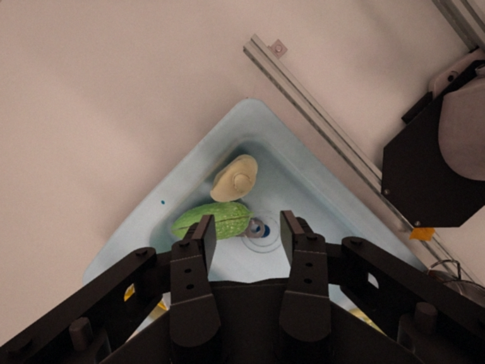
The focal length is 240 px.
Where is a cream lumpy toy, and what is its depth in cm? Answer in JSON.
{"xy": [225, 191], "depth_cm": 21.6}
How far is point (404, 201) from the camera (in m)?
0.316
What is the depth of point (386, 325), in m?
0.086
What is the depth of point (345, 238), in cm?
10.9
